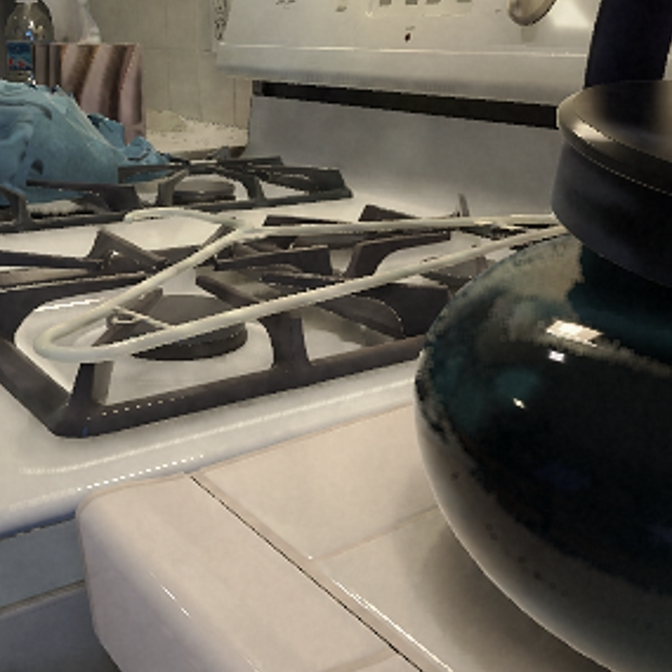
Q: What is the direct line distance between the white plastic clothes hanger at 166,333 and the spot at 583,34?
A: roughly 47.1 centimetres
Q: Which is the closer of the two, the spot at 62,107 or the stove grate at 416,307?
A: The stove grate at 416,307 sits closer.
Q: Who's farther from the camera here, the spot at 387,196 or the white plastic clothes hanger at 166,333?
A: The spot at 387,196 is further.
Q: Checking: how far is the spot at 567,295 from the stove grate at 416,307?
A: Just about 24.1 centimetres.
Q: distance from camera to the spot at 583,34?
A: I'd estimate 68.2 centimetres.
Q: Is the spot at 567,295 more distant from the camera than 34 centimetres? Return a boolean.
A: false
